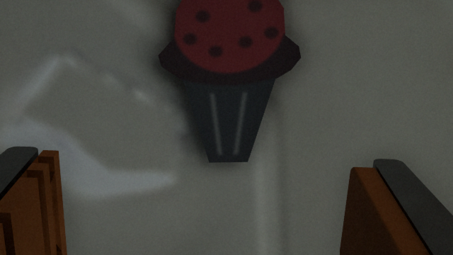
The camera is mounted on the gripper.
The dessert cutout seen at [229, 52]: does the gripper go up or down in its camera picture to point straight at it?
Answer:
up
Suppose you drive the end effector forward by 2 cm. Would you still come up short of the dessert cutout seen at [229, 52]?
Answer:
yep
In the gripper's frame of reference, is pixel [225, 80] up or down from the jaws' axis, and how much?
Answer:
up 1 cm
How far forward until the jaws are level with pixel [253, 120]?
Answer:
3 cm
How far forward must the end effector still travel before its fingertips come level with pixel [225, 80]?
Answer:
3 cm
